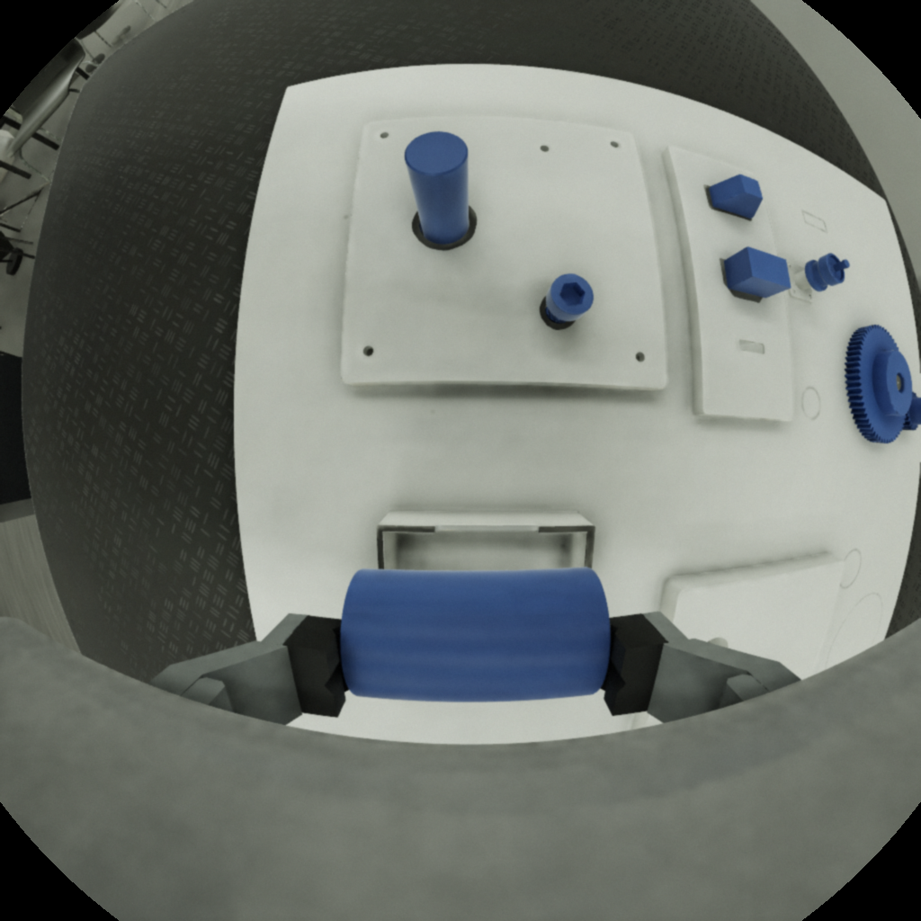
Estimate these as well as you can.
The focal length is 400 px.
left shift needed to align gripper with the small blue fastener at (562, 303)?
No

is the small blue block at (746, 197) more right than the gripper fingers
Yes

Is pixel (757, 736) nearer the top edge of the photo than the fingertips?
No

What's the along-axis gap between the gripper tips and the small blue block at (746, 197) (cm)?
2.8 cm

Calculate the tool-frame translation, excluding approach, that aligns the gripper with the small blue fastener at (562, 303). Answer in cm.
Right 2.4 cm and up 8.6 cm

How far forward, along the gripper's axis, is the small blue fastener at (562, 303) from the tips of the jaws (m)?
0.023 m

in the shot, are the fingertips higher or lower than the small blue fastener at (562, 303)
Lower

